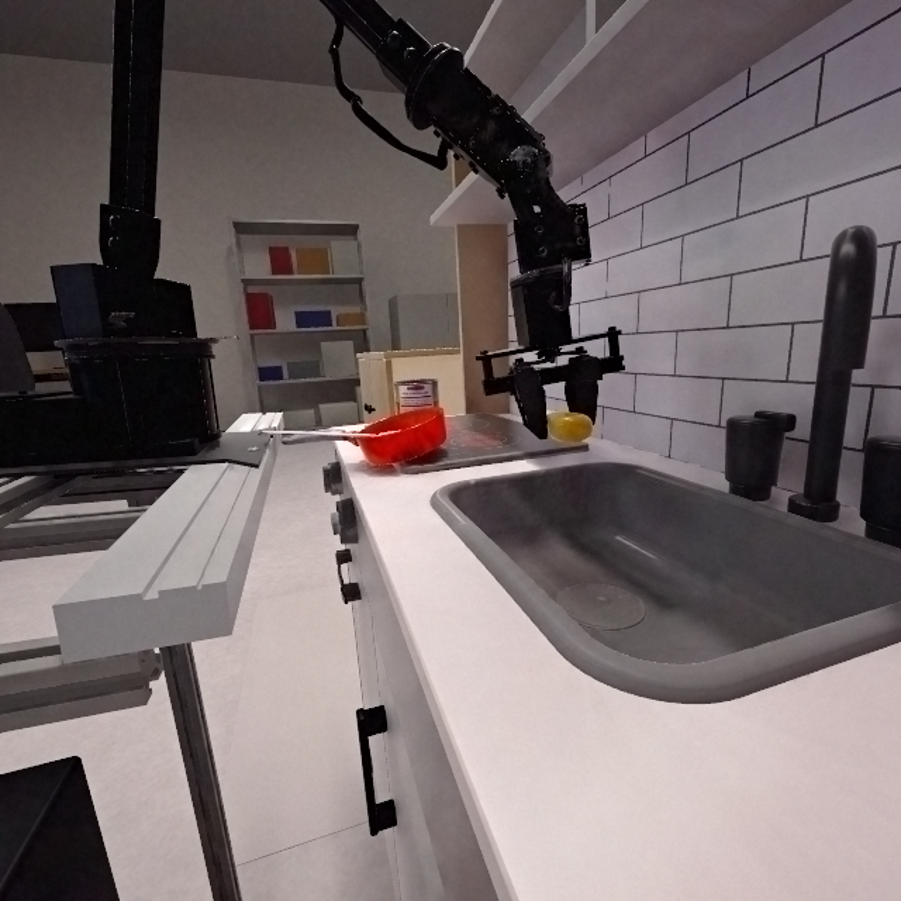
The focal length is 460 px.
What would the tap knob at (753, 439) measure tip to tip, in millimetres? around 47 mm
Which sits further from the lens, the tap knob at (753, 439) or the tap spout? the tap knob
